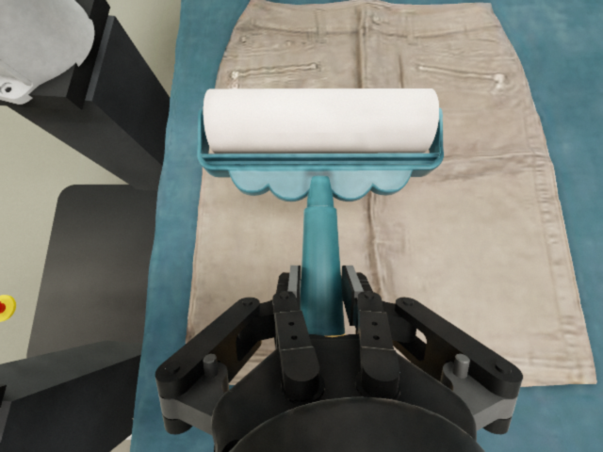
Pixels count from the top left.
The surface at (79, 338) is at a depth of 85.1 cm.
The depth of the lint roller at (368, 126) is 19.9 cm.
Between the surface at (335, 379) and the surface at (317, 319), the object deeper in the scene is the surface at (317, 319).
